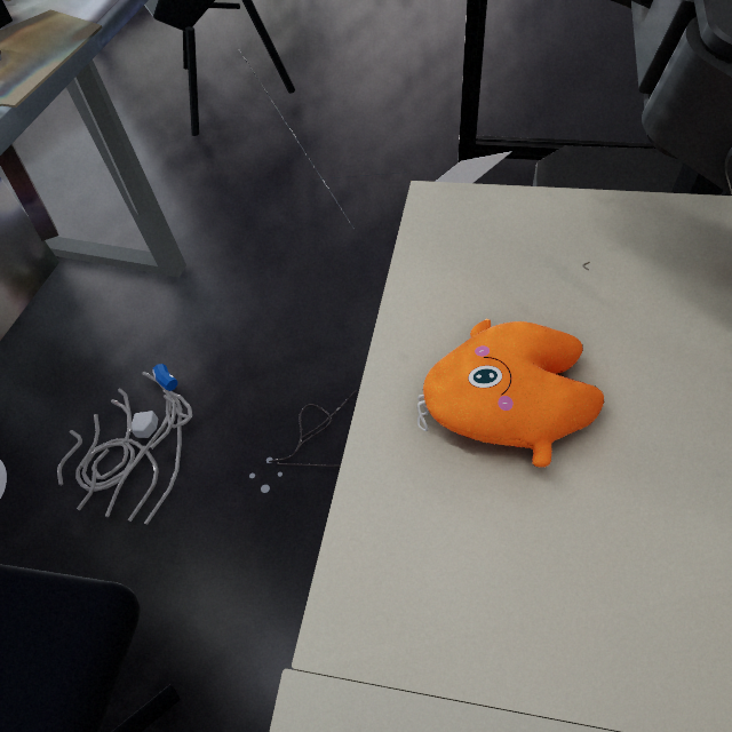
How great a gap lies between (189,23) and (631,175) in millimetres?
1277

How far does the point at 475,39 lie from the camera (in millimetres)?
1279

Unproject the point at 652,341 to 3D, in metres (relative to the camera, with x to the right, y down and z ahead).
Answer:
(0.199, -0.017, 0.421)

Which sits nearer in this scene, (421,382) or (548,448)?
(548,448)

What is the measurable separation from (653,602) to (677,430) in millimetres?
111

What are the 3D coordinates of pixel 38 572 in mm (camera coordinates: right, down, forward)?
(-354, 223, 654)

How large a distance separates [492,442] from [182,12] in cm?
177.3

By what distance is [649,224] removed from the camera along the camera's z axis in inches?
19.09

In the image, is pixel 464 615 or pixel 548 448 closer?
pixel 464 615

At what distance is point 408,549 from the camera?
35.3cm

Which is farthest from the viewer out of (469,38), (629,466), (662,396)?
(469,38)

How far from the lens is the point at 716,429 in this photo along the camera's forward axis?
38.0 cm

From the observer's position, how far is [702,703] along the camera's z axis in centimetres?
29.9

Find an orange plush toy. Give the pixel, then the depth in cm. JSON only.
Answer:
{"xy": [491, 370], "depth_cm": 36.3}

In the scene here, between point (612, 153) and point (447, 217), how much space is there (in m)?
1.031

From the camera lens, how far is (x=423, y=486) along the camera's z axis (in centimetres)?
37.4

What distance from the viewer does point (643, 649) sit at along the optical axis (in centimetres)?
31.4

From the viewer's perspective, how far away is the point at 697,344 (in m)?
0.417
